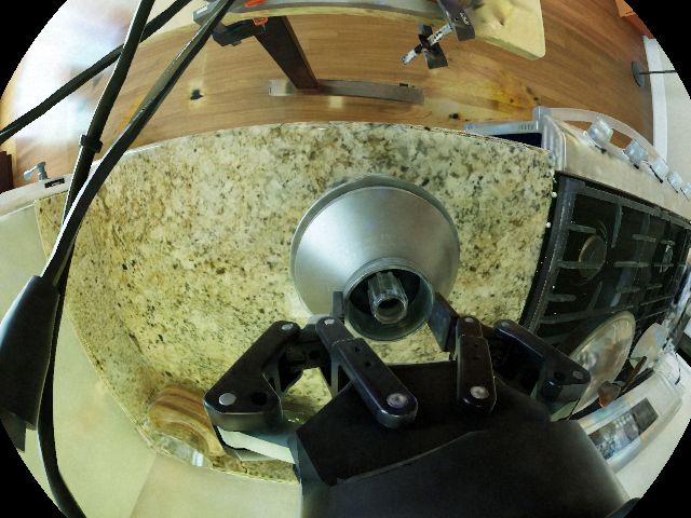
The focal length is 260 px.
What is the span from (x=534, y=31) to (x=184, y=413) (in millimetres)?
904

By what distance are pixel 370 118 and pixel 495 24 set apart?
86.7 centimetres

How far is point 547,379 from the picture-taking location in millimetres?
68

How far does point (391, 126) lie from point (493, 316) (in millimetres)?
316

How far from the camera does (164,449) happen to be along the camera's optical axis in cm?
35.0

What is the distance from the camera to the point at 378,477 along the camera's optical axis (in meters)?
0.031

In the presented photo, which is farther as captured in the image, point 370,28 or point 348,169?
point 370,28

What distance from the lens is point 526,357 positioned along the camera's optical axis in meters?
0.090

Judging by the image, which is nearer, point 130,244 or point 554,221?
point 554,221

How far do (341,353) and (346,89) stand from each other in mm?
1113

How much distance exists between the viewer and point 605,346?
0.254 meters

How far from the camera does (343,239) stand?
16.1 cm

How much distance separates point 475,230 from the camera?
1.014ft

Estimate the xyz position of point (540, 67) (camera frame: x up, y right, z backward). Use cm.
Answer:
(104.9, 106.7, -87.4)

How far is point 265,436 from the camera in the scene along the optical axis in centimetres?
6.1

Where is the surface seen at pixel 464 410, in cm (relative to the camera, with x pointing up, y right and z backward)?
(-4.4, 3.4, -6.1)

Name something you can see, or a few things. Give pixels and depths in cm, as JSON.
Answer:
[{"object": "bowl", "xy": [183, 449], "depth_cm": 38.0}, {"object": "stove grate", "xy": [537, 304], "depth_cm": 33.0}, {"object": "large pan", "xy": [576, 341], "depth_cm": 28.8}]

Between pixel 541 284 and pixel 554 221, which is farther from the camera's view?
pixel 541 284
